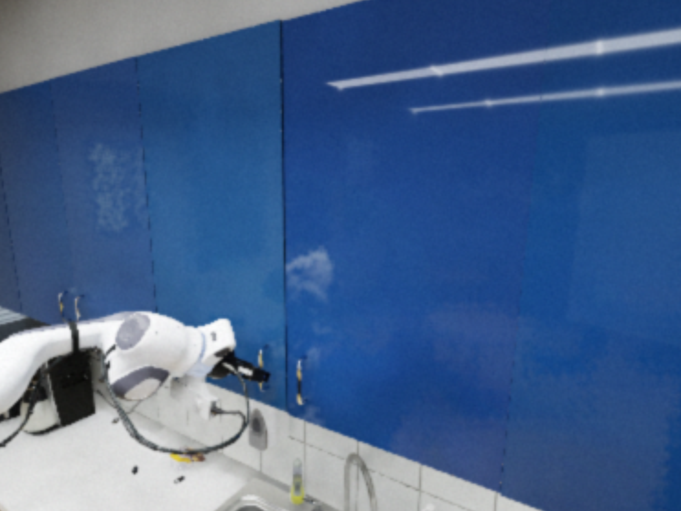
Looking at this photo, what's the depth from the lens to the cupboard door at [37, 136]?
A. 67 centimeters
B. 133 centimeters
B. 133 centimeters
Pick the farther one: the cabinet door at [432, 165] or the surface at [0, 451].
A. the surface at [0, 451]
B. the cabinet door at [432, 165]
A. the surface at [0, 451]
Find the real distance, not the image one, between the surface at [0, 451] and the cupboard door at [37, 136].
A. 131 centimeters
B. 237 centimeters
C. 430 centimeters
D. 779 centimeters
A. 131 centimeters
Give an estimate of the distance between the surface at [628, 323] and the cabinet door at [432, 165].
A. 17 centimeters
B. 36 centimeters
B. 36 centimeters
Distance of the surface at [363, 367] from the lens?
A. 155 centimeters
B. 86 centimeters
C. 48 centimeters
B. 86 centimeters
